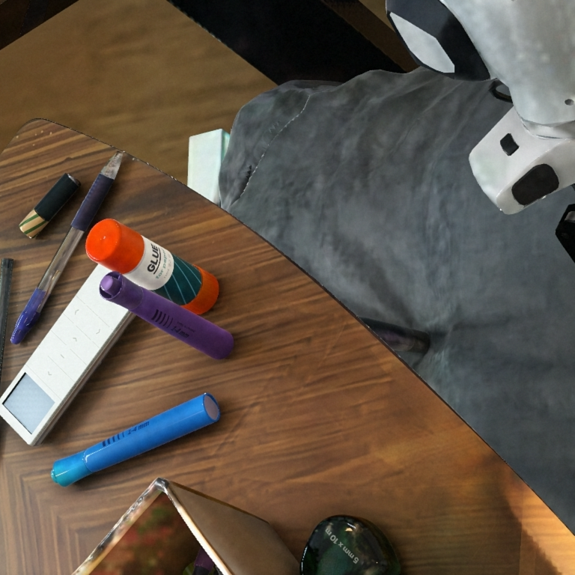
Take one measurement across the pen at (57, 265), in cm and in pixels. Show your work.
Physical span ≈ 14.4 cm
Edges: (14, 344), (120, 152)
Span in the image = √((120 − 14)² + (344 − 152)²) = 219 px
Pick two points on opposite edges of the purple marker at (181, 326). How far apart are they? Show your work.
Physical span ≈ 1.8 cm
Edges: (175, 337), (190, 310)
Span in the image = √((190 − 175)² + (337 − 310)²) = 31 px
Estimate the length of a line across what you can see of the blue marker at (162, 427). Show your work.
Physical span ≈ 9.4 cm
Edges: (84, 461), (217, 404)
Span in the image = √((217 − 84)² + (461 − 404)²) = 145 px
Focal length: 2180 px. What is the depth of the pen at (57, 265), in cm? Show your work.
Depth = focal length × physical span ÷ span in the image = 2180 × 14.4 ÷ 219 = 143.3 cm
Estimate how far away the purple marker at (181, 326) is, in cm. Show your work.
Depth = focal length × physical span ÷ span in the image = 2180 × 1.8 ÷ 31 = 126.6 cm
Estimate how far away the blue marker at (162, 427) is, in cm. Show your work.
Depth = focal length × physical span ÷ span in the image = 2180 × 9.4 ÷ 145 = 141.3 cm
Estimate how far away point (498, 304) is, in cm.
181.0
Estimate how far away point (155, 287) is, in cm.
131.8
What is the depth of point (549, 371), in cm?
175.8
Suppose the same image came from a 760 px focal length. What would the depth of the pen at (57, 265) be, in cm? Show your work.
Depth = focal length × physical span ÷ span in the image = 760 × 14.4 ÷ 219 = 50.0 cm
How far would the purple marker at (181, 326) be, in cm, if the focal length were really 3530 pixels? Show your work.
Depth = focal length × physical span ÷ span in the image = 3530 × 1.8 ÷ 31 = 205.0 cm
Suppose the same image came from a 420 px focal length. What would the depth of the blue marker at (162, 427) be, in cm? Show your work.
Depth = focal length × physical span ÷ span in the image = 420 × 9.4 ÷ 145 = 27.2 cm
